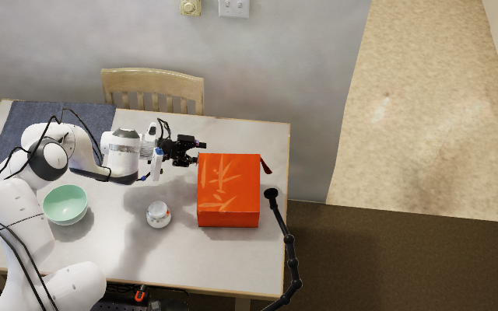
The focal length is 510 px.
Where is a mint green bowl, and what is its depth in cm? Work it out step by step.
Pixel: (72, 197)
Edges: (42, 204), (87, 204)
Size in pixels = 87 - 42 = 45 px
True size ≈ 15.8 cm
Distance from the camera = focal length · true size / size in pixels = 510 · 15.8 / 45 = 179.1 cm
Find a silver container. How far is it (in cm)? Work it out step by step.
Pixel: (158, 224)
Edges: (147, 220), (170, 215)
Size in pixels = √((170 - 147)² + (220 - 215)²) = 24 px
True size ≈ 7.9 cm
Distance from the camera = focal length · true size / size in pixels = 510 · 7.9 / 24 = 167.9 cm
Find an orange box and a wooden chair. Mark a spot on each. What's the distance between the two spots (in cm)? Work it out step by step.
Orange box: pixel (233, 187), depth ≈ 171.7 cm
Wooden chair: pixel (116, 78), depth ≈ 207.5 cm
Offset in the image plane ≈ 64.5 cm
Depth offset = 207.5 - 171.7 = 35.8 cm
Distance = √(offset in the image plane² + depth offset²) = √(64.5² + 35.8²) = 73.8 cm
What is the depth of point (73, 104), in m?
2.123
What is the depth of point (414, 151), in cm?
301.4
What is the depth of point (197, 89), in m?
2.062
